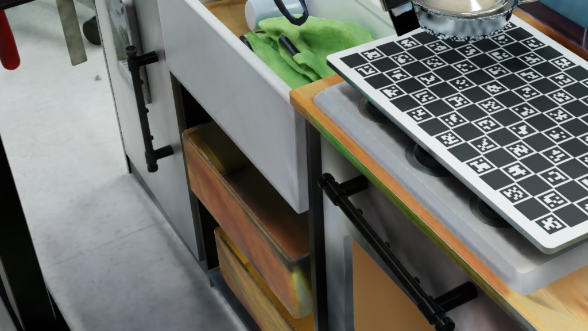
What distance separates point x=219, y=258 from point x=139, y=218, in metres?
I get 0.26 metres.
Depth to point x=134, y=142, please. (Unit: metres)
1.60 metres.
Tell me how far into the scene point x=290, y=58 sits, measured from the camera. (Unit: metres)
Close to 1.09 metres.
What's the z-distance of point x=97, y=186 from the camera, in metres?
Depth: 1.71 metres.
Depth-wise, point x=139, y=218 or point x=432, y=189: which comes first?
It looks like point x=432, y=189 is nearer.
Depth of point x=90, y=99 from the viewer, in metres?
The camera is 1.92 metres from point x=90, y=99.
